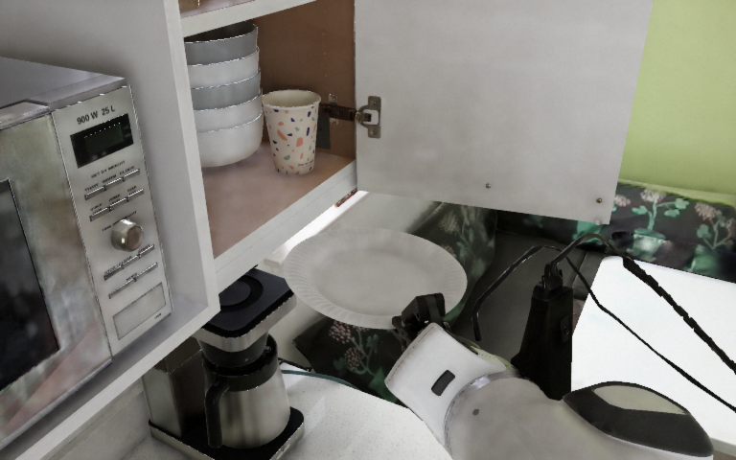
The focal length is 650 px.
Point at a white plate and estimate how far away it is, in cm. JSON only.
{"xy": [403, 267], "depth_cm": 83.8}
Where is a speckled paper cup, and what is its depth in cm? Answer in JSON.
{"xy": [302, 115], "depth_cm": 93.8}
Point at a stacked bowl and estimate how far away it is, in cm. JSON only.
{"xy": [231, 119], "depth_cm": 96.4}
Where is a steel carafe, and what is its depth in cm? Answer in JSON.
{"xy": [233, 415], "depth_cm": 113.0}
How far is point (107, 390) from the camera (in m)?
0.631
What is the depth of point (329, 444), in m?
1.236
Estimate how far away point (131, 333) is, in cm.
65.9
